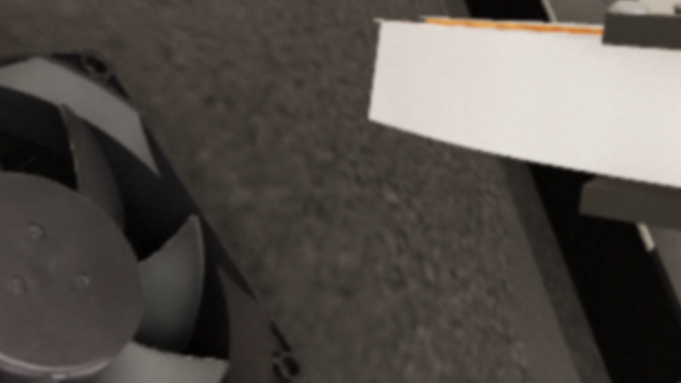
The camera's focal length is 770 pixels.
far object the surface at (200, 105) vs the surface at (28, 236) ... the surface at (200, 105)
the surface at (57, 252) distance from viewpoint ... 15.1 centimeters
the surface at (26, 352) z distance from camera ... 13.6 centimeters
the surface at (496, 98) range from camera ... 10.0 centimeters
